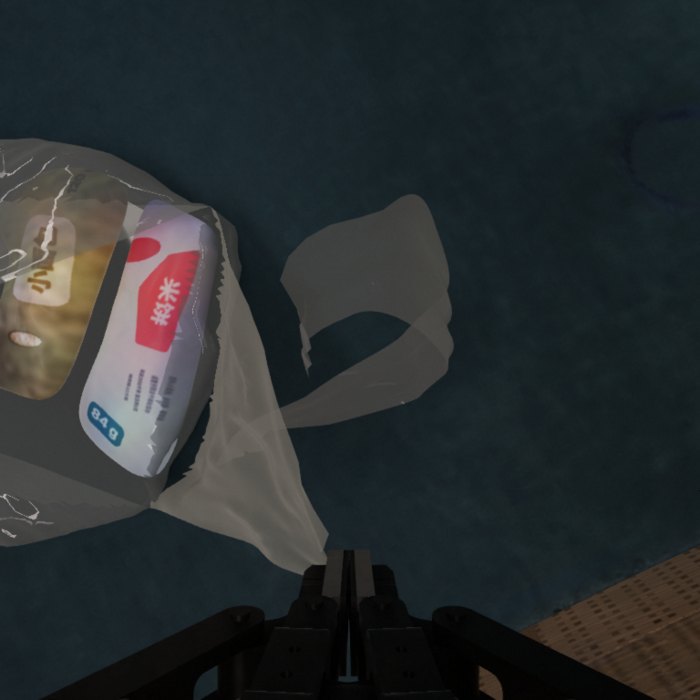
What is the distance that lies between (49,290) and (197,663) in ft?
1.078

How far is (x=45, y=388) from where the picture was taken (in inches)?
16.26

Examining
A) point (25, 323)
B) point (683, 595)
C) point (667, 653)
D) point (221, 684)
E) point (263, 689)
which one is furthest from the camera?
point (683, 595)

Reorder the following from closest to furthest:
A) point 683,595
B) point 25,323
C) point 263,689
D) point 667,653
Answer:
point 263,689 → point 25,323 → point 667,653 → point 683,595

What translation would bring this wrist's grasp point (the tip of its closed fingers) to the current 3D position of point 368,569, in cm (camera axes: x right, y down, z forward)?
(0.6, -1.0, -1.2)

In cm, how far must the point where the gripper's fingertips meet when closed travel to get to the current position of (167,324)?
25.3

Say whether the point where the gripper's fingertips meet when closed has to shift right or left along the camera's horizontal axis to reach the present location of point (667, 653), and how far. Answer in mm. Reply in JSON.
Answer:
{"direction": "right", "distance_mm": 435}

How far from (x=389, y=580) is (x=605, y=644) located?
888 millimetres

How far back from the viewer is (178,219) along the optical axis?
41.5 cm

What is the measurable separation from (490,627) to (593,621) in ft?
3.170

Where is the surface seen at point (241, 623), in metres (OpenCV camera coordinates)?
(-0.026, 0.066, 0.148)

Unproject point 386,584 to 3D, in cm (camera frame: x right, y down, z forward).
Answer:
(1.1, 6.9, 18.2)

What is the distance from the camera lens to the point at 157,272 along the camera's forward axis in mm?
404

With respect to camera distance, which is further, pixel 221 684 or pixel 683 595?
pixel 683 595

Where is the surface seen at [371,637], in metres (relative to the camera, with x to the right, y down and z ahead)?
(0.005, 0.062, 0.132)

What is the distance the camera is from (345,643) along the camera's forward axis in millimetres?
165

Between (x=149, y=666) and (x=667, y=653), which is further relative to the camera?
(x=667, y=653)

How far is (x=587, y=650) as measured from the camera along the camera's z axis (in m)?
0.911

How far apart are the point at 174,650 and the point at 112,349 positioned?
30.5 cm

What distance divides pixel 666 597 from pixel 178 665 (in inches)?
40.43

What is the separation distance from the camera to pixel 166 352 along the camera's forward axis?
0.400 metres

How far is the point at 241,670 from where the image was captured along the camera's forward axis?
14.6 cm

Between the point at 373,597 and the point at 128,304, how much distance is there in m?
0.304

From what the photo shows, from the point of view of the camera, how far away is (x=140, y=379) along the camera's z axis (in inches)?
15.69

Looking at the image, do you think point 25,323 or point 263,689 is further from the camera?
point 25,323

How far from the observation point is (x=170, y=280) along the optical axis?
400 mm

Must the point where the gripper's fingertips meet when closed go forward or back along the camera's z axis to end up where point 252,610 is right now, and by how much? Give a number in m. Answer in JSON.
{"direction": "back", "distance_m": 0.040}
